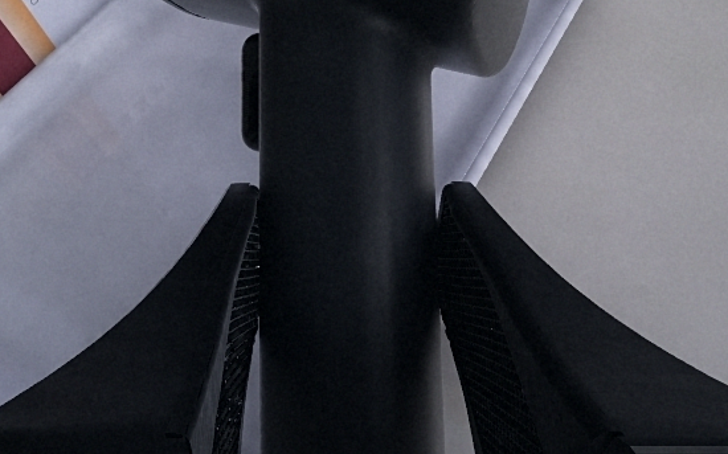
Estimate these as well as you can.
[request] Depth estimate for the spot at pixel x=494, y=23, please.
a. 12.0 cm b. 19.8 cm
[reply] a
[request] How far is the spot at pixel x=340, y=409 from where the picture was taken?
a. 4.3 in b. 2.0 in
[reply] a
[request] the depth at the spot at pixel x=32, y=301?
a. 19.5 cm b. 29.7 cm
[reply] a
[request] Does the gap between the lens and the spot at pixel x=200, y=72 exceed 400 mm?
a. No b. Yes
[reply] a
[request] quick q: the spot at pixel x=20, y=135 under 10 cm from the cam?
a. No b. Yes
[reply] a
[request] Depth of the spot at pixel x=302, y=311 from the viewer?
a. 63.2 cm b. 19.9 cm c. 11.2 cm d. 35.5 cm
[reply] c
